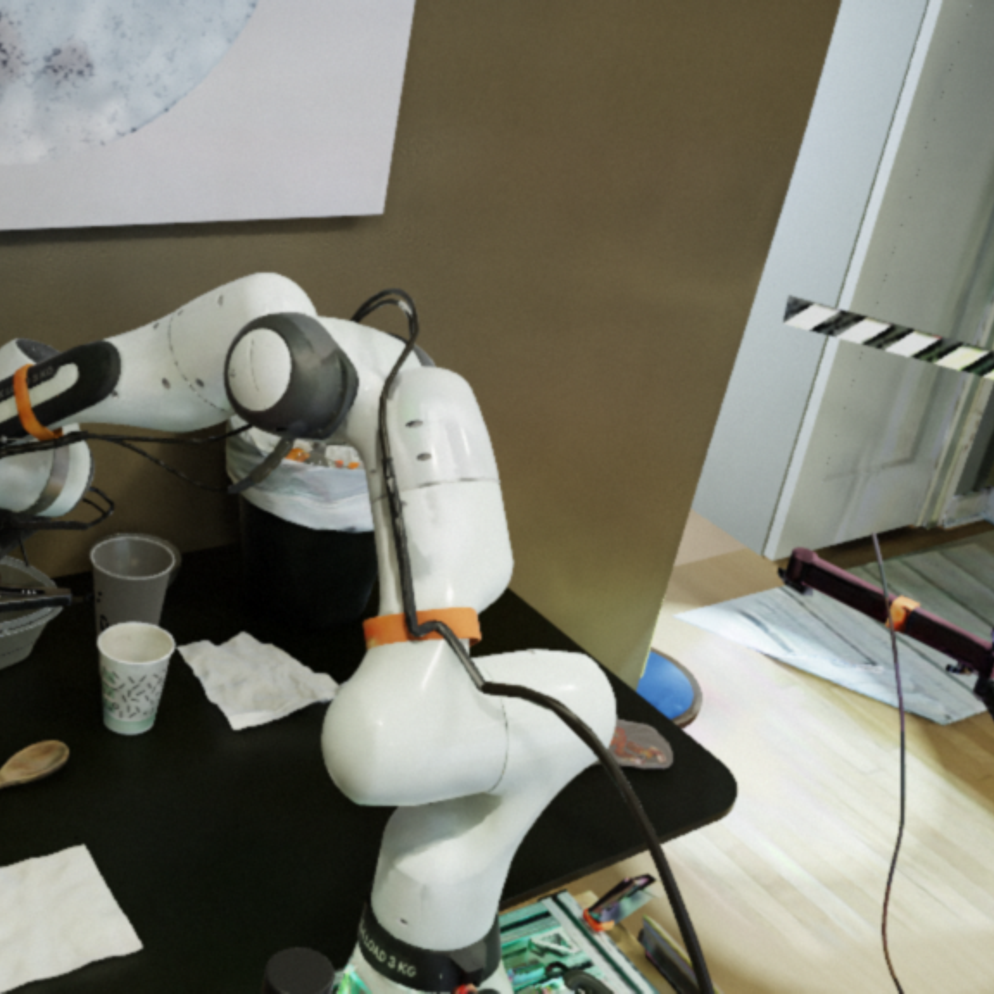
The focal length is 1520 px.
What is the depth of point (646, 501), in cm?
287.1
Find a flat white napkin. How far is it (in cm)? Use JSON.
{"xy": [31, 927], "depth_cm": 152.4}
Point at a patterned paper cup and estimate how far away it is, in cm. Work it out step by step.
Pixel: (130, 685)
Edge pixels: (135, 623), (135, 733)
Size in the image = 733 − 623 = 110 px
Real size ≈ 13.1 cm
Depth = focal length × real size / size in the image = 1520 × 13.1 / 110 = 181.0 cm
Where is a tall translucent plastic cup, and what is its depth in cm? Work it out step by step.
Pixel: (137, 570)
Edge pixels: (95, 588), (167, 585)
Size in the image = √((167 − 95)² + (588 − 585)²) = 72 px
Real size ≈ 8.4 cm
Depth = focal length × real size / size in the image = 1520 × 8.4 / 72 = 177.3 cm
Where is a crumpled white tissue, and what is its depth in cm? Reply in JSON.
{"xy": [244, 677], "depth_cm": 197.0}
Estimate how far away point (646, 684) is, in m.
3.383
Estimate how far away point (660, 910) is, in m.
2.795
